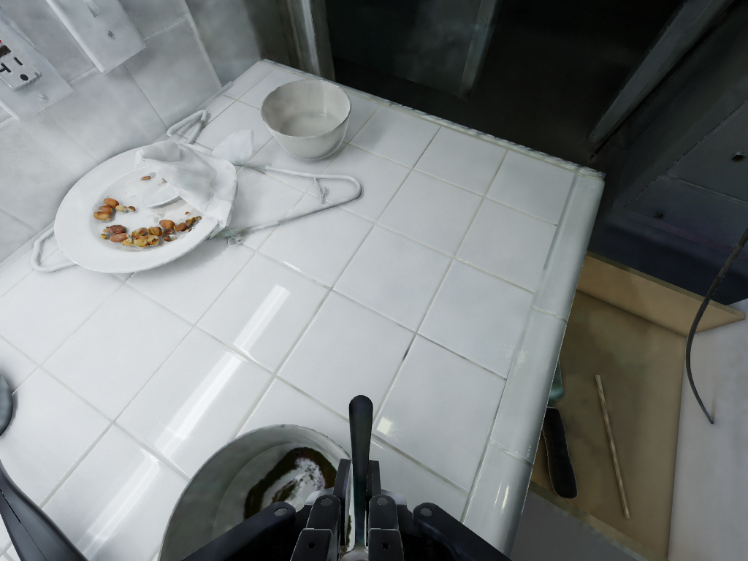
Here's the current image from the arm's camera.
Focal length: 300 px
**How far are the pincers' tips from the white paper located at column 213, row 177 (centimeters)? Just the number.**
36.4

**How far are the pincers' tips from the white clothes hanger located at column 313, row 176 (centimeters)? Just the number.**
37.4

